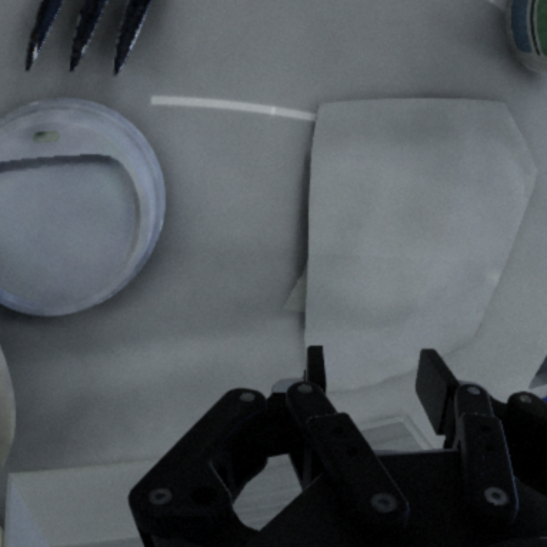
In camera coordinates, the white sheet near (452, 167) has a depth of 18.9 cm.
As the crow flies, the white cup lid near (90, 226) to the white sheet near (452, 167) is 17.3 cm.
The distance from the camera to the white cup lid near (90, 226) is 13.6 cm.
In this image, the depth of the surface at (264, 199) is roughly 17.4 cm.
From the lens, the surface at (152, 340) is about 18.5 cm away.
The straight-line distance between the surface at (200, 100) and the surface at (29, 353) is 13.7 cm.
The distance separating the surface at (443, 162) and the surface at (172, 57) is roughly 13.8 cm.
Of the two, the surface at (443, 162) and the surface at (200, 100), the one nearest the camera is the surface at (200, 100).
